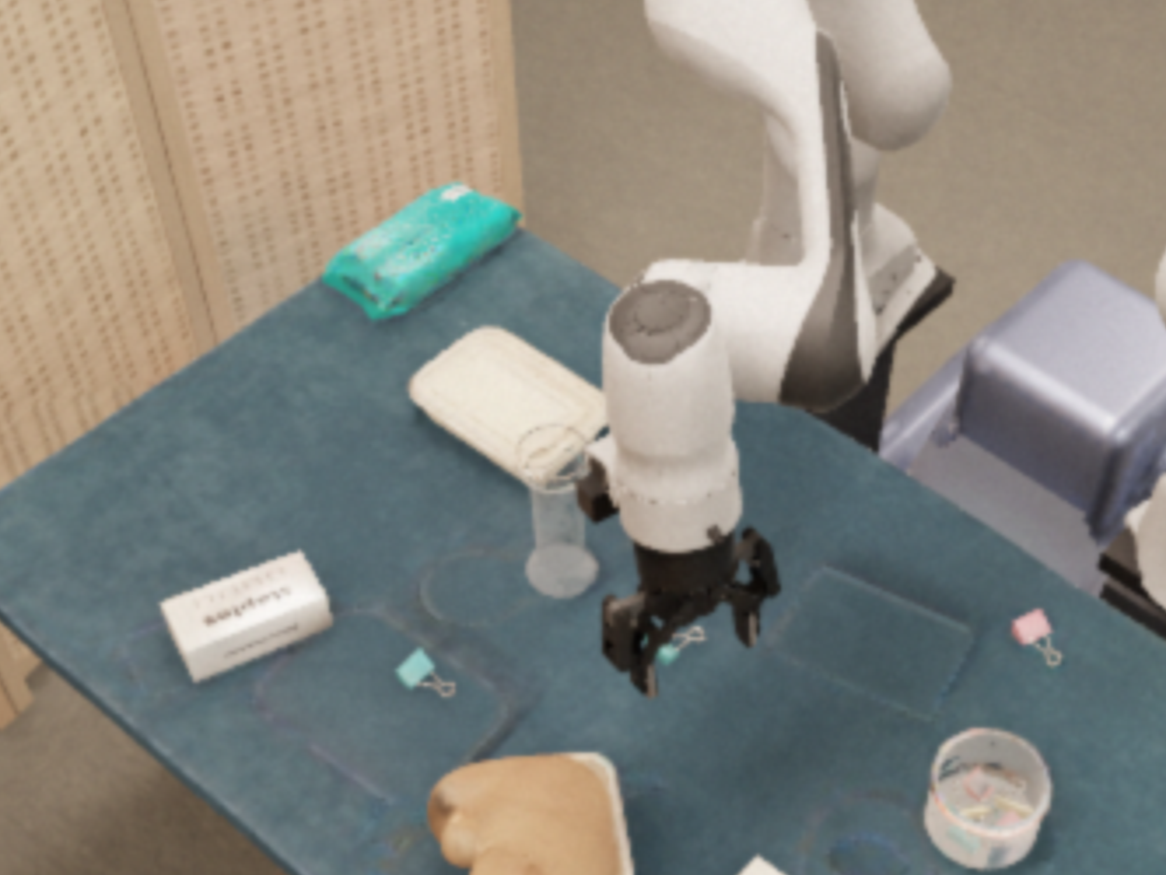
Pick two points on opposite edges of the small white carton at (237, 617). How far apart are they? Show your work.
True span ≈ 13.5 cm
Edges: (175, 643), (319, 584)
Span in pixels = √((319 - 175)² + (643 - 584)²) = 156 px
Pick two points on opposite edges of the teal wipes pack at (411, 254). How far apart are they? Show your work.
True span ≈ 18.8 cm
Edges: (348, 297), (495, 199)
Span in pixels = √((495 - 348)² + (297 - 199)²) = 177 px
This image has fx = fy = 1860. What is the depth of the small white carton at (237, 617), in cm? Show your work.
Depth = focal length × true span / span in pixels = 1860 × 13.5 / 156 = 161.0 cm
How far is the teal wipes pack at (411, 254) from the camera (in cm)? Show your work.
Depth = focal length × true span / span in pixels = 1860 × 18.8 / 177 = 197.6 cm
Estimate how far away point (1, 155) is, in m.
2.036
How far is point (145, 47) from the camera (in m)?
2.155
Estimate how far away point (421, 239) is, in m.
1.931
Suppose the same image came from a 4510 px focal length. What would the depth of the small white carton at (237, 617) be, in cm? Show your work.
Depth = focal length × true span / span in pixels = 4510 × 13.5 / 156 = 390.3 cm
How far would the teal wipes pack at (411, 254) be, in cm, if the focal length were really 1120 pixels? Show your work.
Depth = focal length × true span / span in pixels = 1120 × 18.8 / 177 = 119.0 cm
